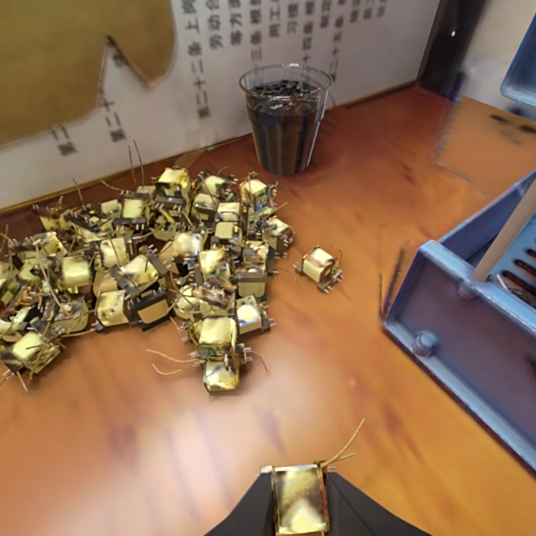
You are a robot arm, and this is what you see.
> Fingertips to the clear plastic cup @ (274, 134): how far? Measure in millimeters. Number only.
188
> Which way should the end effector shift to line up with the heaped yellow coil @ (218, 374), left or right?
left
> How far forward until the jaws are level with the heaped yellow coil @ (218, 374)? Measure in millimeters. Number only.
42
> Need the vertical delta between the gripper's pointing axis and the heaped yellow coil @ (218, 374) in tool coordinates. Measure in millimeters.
up by 17
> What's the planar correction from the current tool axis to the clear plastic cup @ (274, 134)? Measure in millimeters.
left by 5, up by 145
